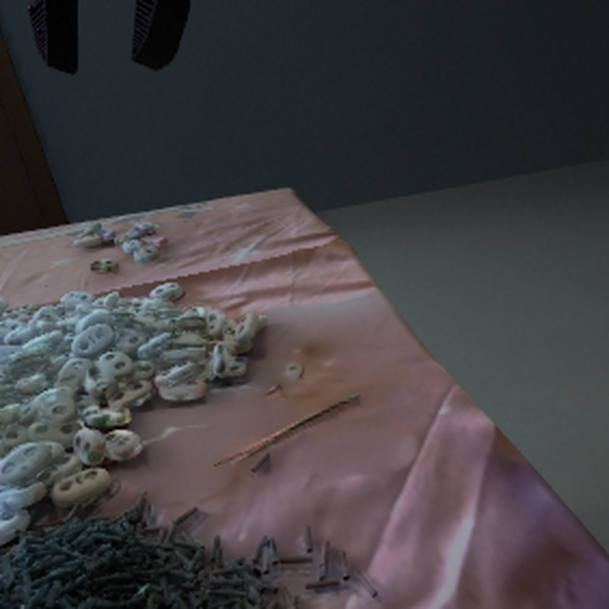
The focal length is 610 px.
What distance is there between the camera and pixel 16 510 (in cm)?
22.7

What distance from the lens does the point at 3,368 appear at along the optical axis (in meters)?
0.303

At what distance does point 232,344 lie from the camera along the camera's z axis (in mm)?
334

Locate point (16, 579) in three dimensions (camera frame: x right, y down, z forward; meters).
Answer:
(-0.089, 0.087, 0.178)

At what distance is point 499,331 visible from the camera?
1.836m

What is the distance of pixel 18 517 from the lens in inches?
8.78

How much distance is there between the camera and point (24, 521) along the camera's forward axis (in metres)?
0.223

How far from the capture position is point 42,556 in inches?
7.37

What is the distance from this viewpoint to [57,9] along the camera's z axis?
0.535m

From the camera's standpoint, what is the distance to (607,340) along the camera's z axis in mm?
1710
